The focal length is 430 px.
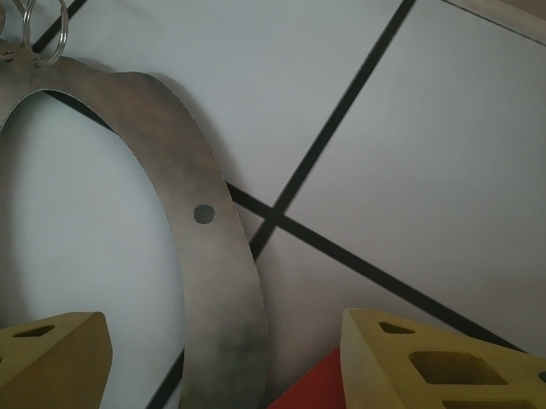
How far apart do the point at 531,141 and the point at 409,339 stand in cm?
9.5

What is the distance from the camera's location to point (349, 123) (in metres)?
0.135

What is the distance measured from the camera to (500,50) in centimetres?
14.2

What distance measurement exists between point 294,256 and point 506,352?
66 millimetres

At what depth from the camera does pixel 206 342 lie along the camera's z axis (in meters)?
0.109

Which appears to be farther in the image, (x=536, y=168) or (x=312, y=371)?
(x=536, y=168)

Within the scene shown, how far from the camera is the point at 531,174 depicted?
128 millimetres

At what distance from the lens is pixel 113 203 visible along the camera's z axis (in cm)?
12.8

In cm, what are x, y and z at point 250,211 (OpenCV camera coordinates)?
(-0.7, 0.2, 12.6)

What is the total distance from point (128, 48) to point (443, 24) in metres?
0.107

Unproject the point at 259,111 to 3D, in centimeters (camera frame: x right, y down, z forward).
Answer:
(-0.4, -3.0, 13.7)

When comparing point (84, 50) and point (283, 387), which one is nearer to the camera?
point (283, 387)

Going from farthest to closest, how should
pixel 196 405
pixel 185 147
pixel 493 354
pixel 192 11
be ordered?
pixel 192 11
pixel 185 147
pixel 196 405
pixel 493 354

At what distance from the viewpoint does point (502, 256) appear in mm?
121

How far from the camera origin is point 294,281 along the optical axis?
0.120 m

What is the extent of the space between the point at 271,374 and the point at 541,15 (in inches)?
7.28

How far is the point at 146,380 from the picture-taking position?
0.369ft
